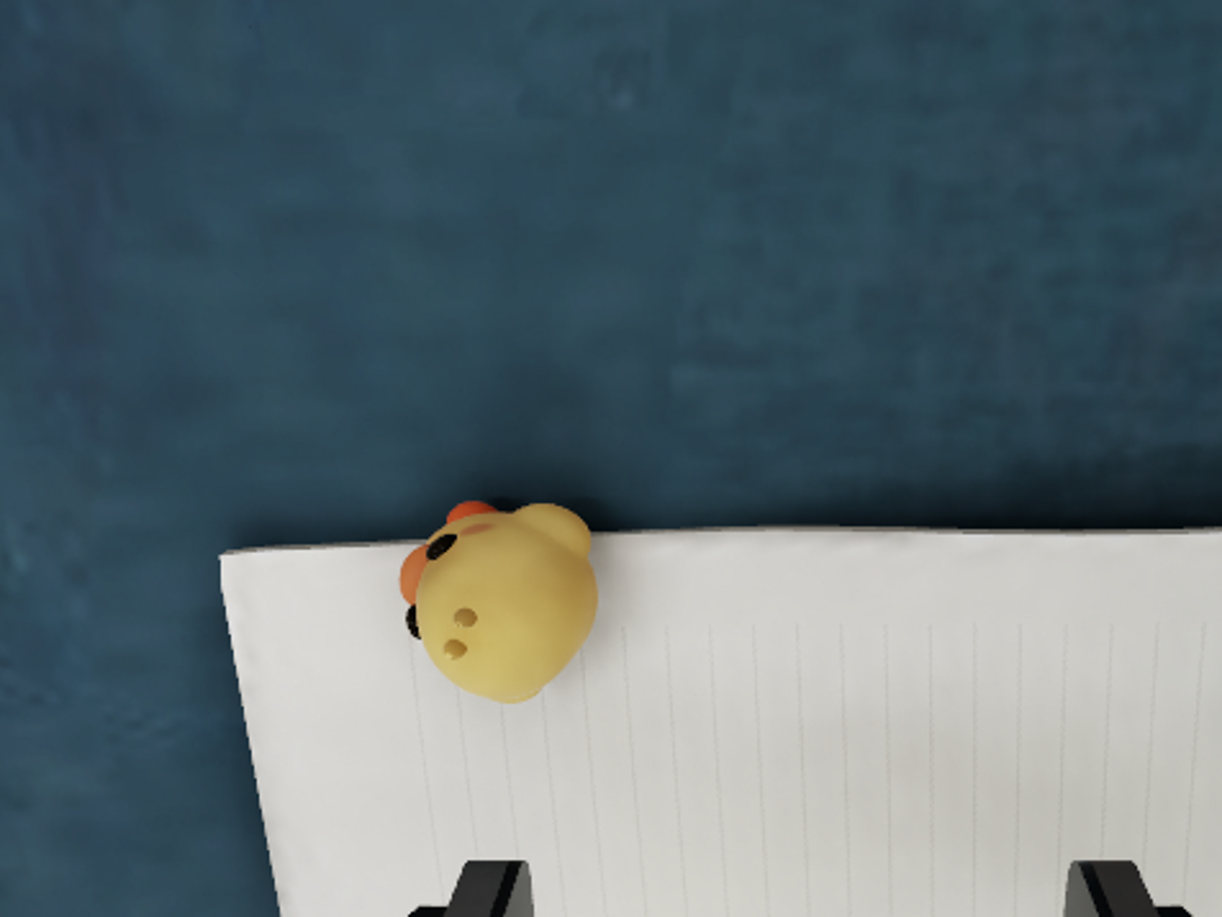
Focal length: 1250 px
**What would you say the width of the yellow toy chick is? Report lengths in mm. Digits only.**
34

